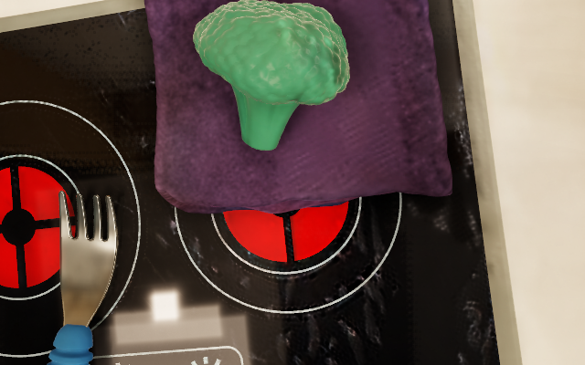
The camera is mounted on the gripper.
Say which is more distant from the camera: the green broccoli near <290, 66> or the blue handled utensil near <91, 260>.

the blue handled utensil

camera to the spot at pixel <467, 15> distance pls

0.195 meters

Report the depth value at the spot at pixel <73, 100>.

0.213 meters

What is the depth value of the spot at pixel <213, 209>?

0.198 meters

Could you estimate how far the spot at pixel <412, 209> is from the camera?

0.194 meters

